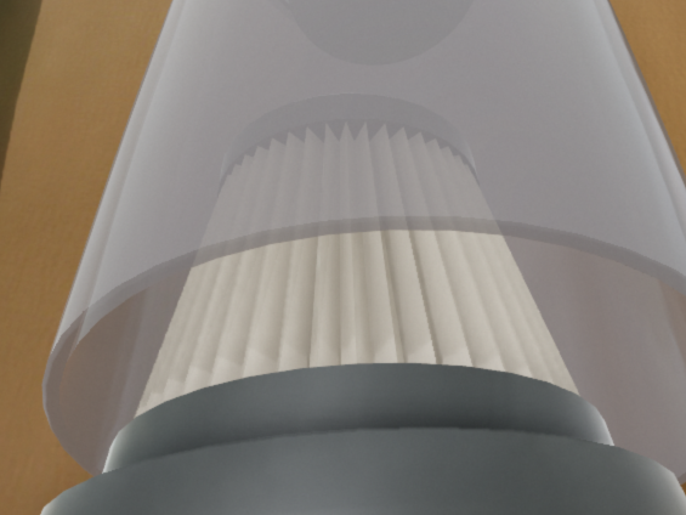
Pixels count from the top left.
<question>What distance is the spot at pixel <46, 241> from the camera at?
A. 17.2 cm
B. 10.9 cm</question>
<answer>A</answer>
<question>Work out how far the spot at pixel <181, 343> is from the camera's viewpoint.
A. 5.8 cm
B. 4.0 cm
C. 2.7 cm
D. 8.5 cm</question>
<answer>D</answer>
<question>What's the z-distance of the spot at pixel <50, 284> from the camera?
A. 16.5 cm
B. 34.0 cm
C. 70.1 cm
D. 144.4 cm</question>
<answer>A</answer>
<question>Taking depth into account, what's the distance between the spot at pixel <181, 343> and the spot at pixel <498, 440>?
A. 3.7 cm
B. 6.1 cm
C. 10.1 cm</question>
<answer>A</answer>
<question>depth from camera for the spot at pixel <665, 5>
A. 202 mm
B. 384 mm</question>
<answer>A</answer>
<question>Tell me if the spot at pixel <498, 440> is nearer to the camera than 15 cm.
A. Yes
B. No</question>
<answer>A</answer>
